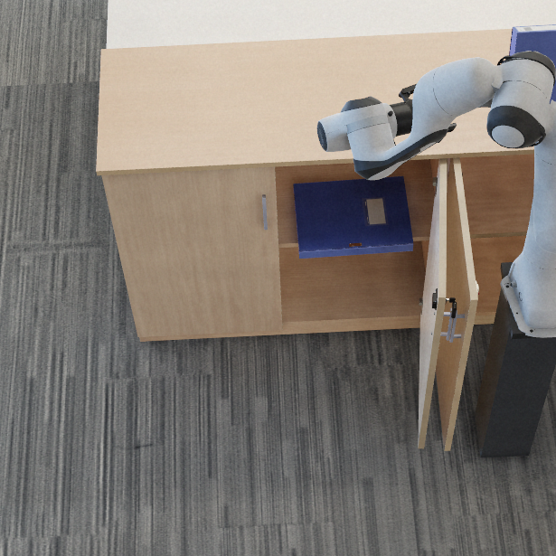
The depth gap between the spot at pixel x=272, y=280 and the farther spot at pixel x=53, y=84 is 0.88 meters.
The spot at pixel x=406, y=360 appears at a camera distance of 4.08 meters.
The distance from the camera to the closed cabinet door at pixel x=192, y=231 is 3.63 meters.
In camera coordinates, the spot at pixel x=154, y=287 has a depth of 3.85 meters.
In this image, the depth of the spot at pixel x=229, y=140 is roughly 3.42 meters.
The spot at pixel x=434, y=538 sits 3.76 meters from the camera.
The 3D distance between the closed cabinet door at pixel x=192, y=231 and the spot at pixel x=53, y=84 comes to 1.35 meters.
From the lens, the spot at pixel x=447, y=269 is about 3.59 meters away.
